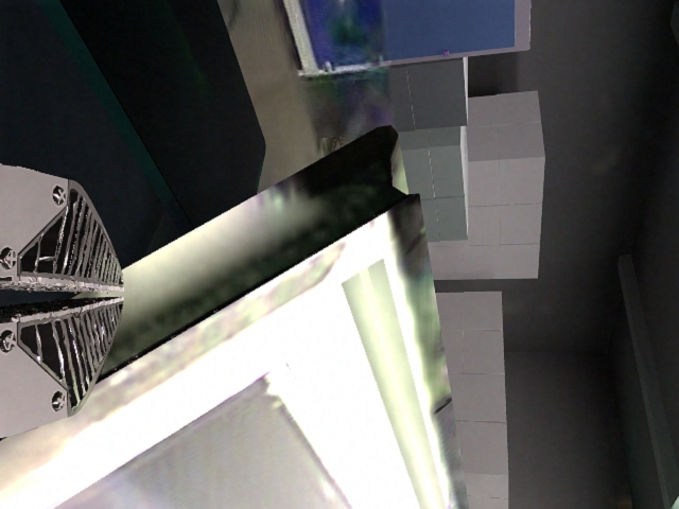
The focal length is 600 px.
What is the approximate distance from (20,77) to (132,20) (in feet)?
0.754

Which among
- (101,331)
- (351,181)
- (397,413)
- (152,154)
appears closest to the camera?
(101,331)

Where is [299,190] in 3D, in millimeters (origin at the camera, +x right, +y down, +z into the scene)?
(-15, -23, 218)

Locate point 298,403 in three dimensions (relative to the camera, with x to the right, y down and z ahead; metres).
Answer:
(-0.019, 0.070, 0.279)

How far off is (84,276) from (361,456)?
233 millimetres

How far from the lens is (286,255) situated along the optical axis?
208mm

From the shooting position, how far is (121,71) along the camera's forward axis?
0.721 metres

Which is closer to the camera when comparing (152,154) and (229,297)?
(229,297)

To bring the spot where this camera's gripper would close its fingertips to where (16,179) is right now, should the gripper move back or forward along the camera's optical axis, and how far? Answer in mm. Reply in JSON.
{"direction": "back", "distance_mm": 68}

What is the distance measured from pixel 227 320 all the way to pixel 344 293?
65mm

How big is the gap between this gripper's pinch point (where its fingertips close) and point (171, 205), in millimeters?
642

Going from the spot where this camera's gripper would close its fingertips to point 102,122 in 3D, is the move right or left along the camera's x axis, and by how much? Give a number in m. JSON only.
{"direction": "left", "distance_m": 0.193}

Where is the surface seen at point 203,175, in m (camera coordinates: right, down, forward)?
(-0.210, -0.122, 0.918)

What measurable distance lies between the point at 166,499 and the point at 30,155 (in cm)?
42.0

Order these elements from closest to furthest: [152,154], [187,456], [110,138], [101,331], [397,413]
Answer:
[101,331] → [187,456] → [397,413] → [110,138] → [152,154]

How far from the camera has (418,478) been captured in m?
0.400

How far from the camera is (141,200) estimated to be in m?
0.745

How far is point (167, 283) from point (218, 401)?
6.3cm

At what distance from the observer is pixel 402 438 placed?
0.352 meters

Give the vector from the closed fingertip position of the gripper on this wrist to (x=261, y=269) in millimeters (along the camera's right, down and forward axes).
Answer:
(49, -8, 9)

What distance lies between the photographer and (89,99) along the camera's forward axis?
2.145ft

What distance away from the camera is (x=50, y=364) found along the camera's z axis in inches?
5.63

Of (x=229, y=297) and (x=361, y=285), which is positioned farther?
(x=361, y=285)

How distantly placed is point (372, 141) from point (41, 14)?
0.514 metres

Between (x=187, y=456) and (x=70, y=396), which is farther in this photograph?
(x=187, y=456)

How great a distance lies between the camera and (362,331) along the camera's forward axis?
26.6cm

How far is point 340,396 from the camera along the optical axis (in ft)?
0.960
